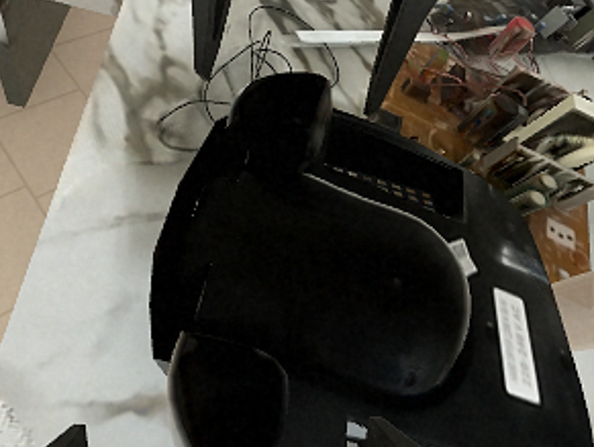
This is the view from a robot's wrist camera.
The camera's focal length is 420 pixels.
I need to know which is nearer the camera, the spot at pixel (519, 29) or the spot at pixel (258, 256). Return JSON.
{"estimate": "spot at pixel (258, 256)"}
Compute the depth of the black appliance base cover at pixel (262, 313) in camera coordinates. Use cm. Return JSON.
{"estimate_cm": 13.8}
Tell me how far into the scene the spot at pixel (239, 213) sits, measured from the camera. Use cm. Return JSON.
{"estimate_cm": 14.4}
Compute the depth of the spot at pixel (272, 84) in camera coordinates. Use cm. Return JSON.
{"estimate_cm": 16.0}
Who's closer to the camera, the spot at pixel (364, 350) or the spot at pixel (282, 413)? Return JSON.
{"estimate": "spot at pixel (282, 413)"}
